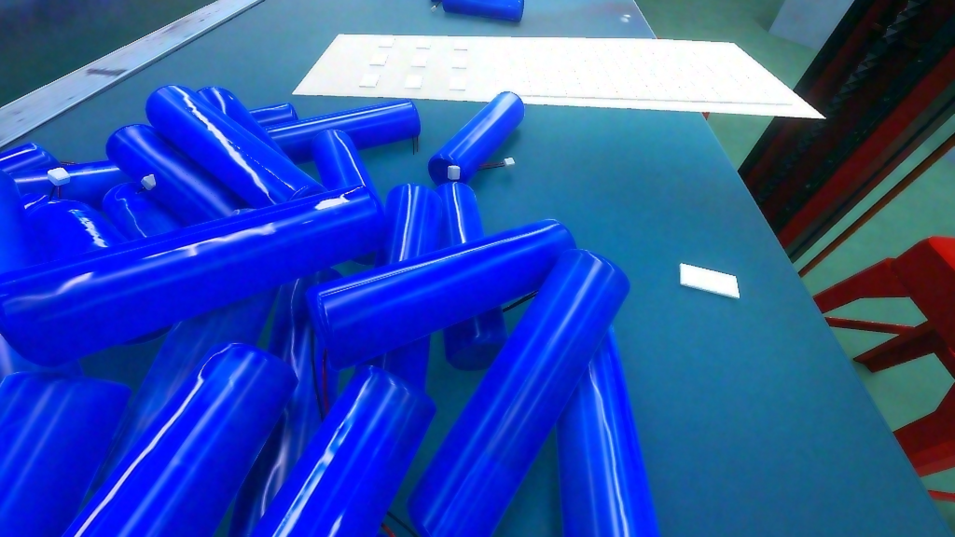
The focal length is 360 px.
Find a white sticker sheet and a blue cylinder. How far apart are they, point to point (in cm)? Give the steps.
White sticker sheet: pixel (682, 61), depth ≈ 25.9 cm
Blue cylinder: pixel (485, 474), depth ≈ 6.9 cm
Difference across the image ≈ 23.6 cm
Depth difference = 25.9 - 6.9 = 19.0 cm
Straight-line distance = sqrt(difference across the image^2 + depth difference^2) = sqrt(23.6^2 + 19.0^2) = 30.3 cm
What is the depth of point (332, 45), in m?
0.260
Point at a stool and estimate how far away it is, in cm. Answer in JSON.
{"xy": [927, 263], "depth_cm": 55.9}
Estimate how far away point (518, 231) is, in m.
0.095
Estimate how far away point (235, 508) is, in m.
0.070
